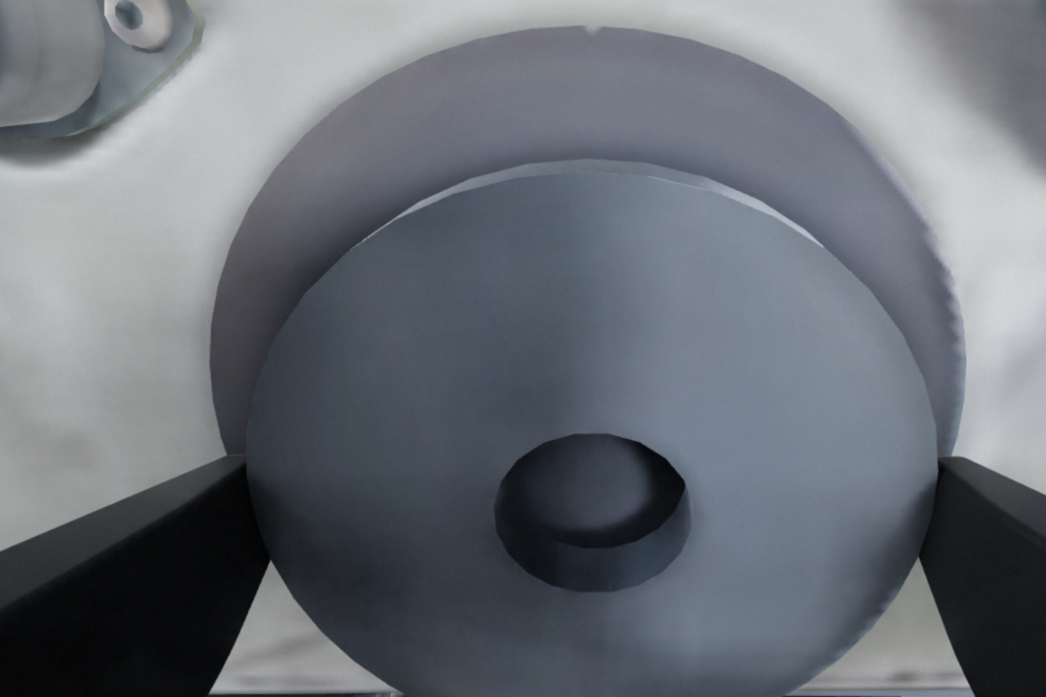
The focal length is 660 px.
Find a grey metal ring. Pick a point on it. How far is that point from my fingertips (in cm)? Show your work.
Where the fingertips would meet: at (581, 496), depth ≈ 7.7 cm
Grey metal ring: at (448, 403), depth ≈ 6.6 cm
Forward = object depth - fingertip depth = 6.6 - 7.7 = -1.1 cm
Right of the fingertips ≈ -1.3 cm
Down from the fingertips ≈ -1.2 cm
Straight-line distance = √(forward² + right² + down²) = √((-1.1)² + (-1.3)² + (-1.2)²) = 2.1 cm
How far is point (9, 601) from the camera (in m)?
0.05
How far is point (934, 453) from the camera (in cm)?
6.9
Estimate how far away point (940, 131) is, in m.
0.08
